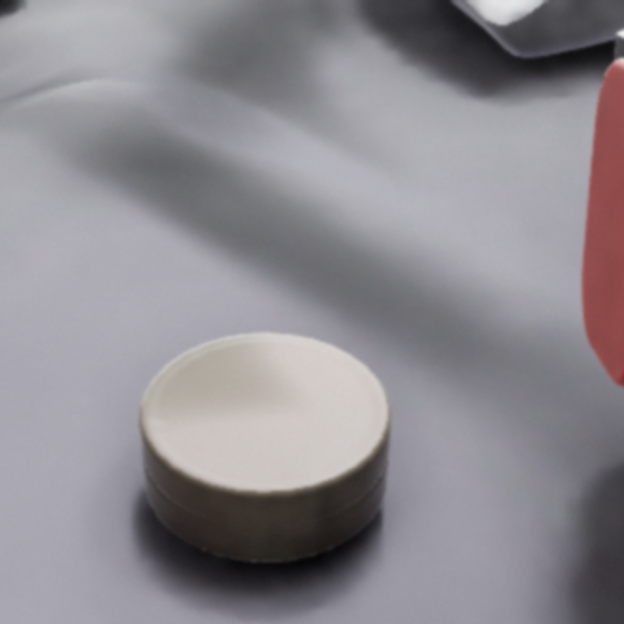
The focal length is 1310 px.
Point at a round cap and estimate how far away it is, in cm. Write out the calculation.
Pixel: (259, 478)
Endpoints: (141, 447), (390, 447)
Size in pixels = 390 − 141 = 249 px
True size ≈ 3.2 cm
Distance from the camera = focal length × true size ÷ size in pixels = 1310 × 3.2 ÷ 249 = 16.8 cm
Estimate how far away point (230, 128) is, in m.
0.26
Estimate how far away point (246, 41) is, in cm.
29.3
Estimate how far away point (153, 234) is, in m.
0.23
